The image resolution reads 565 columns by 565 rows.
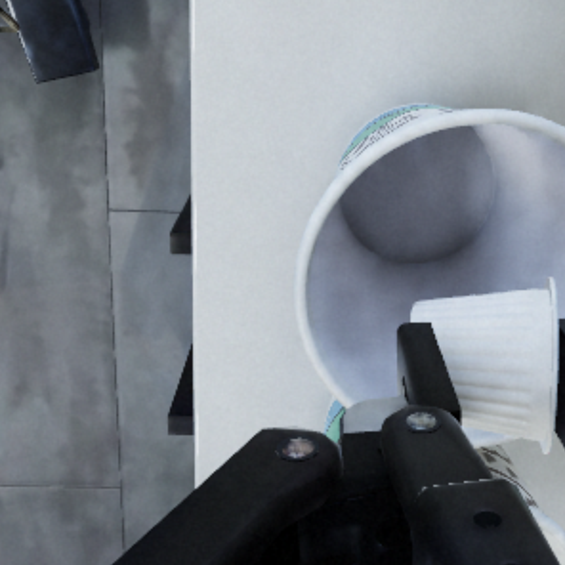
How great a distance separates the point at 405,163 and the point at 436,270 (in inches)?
1.62

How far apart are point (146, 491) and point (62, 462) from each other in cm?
14.0

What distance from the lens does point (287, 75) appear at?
0.976 feet

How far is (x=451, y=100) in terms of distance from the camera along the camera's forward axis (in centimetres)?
29.9

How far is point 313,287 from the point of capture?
0.219 m

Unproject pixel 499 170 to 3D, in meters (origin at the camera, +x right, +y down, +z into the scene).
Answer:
(0.078, -0.040, 0.294)

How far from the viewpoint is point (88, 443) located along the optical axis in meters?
1.347

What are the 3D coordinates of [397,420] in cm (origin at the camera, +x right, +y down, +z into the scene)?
(1.7, 2.0, 12.2)

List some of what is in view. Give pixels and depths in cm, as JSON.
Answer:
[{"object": "small creamer tub", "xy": [520, 340], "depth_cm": 15.7}]

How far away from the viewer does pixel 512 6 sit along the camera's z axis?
0.287 m

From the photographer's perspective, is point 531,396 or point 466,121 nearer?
point 531,396

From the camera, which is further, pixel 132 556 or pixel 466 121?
pixel 466 121

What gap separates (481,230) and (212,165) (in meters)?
0.103

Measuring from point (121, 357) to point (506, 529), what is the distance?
123.7cm

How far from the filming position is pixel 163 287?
4.111 feet

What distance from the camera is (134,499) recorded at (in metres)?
1.380

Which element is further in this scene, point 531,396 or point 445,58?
point 445,58

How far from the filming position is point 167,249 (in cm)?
123.2
